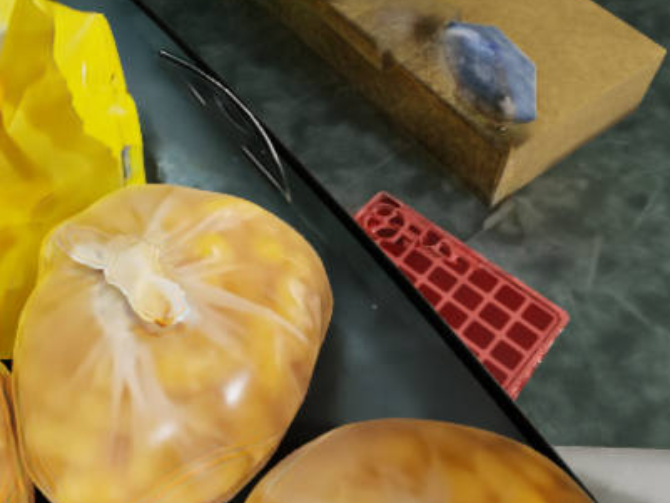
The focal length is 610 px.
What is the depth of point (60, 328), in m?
0.24
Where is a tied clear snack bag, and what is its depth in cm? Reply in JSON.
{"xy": [131, 396], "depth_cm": 22.2}
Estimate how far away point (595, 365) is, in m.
1.39
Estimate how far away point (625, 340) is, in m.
1.41
